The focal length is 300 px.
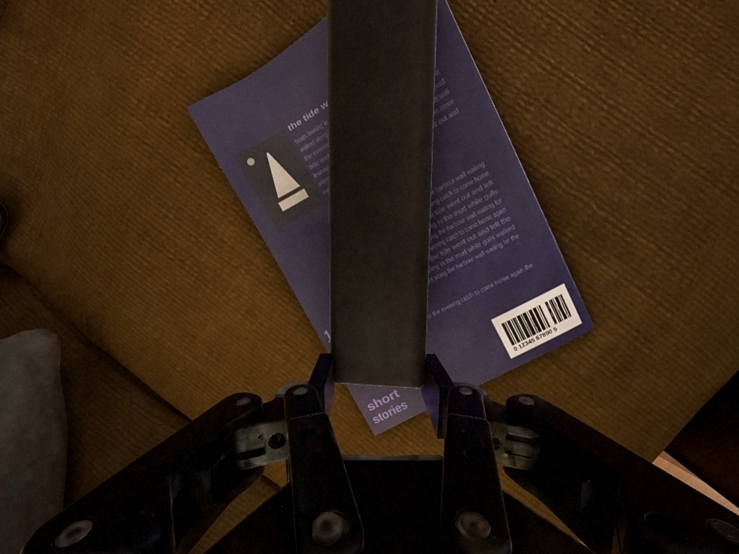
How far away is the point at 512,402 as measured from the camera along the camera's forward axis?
0.336 ft

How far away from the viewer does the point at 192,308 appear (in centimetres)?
21.4

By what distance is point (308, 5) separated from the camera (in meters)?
0.18

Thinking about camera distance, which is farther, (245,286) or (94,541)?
(245,286)

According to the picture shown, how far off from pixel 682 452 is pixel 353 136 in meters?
0.34

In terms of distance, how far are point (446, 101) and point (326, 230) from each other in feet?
0.32

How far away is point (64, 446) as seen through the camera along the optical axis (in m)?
0.22

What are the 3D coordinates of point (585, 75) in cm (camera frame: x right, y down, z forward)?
(12.7, -12.0, 17.9)

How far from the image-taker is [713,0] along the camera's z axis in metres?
0.18

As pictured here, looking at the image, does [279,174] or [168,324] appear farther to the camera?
[168,324]

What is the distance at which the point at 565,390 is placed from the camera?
0.20 m

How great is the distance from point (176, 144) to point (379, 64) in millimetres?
154

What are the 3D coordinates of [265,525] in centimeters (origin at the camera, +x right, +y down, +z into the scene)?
(-2.1, 5.0, 6.0)

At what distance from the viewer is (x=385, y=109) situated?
13.0 cm

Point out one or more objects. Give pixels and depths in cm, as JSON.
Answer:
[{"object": "dark remote", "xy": [378, 172], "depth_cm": 13.4}]

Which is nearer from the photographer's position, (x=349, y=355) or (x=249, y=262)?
(x=349, y=355)

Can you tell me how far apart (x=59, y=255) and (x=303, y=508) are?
0.974ft

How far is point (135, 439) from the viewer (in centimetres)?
23.8
